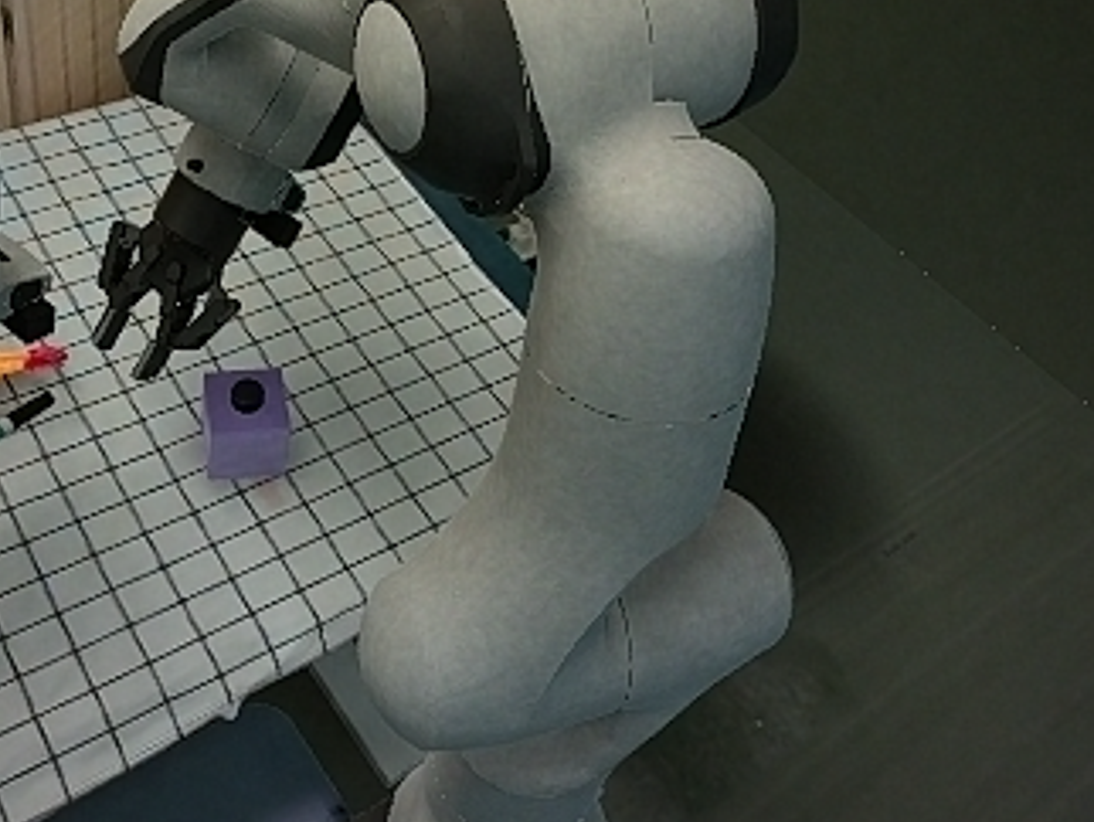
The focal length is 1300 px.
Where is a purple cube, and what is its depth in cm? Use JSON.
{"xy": [249, 443], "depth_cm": 115.4}
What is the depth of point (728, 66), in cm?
59.0
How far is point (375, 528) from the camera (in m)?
1.171
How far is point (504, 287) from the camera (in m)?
1.410
